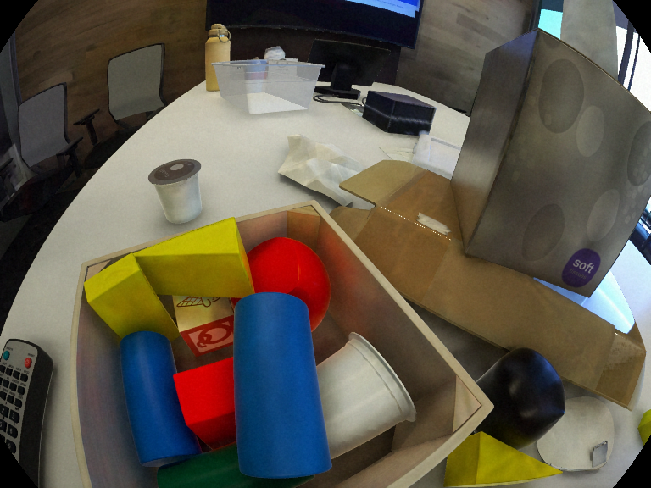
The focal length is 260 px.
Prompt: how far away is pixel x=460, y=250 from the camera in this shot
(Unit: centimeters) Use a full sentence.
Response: Seen from the camera, pixel x=460, y=250 lies at a depth of 14 cm.

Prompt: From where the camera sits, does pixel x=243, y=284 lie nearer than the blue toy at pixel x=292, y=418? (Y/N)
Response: N

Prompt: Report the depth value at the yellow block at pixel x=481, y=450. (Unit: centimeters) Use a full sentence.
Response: The yellow block at pixel x=481, y=450 appears at a camera distance of 7 cm.

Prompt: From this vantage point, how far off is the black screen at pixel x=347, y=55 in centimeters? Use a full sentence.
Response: Judging by eye, the black screen at pixel x=347, y=55 is 67 cm from the camera.

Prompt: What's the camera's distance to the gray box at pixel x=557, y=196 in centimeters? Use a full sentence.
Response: The camera sees the gray box at pixel x=557, y=196 at a depth of 10 cm.

